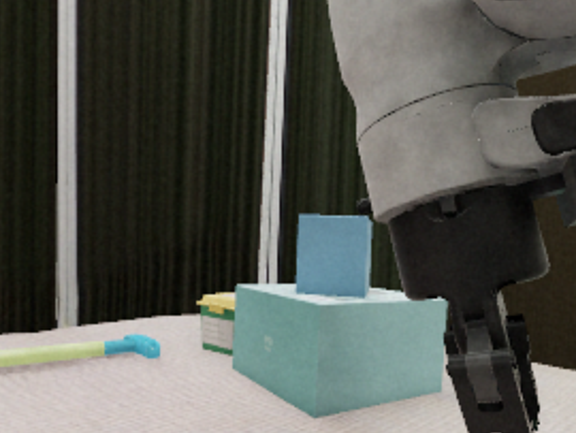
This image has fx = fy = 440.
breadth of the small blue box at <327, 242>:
72 millimeters
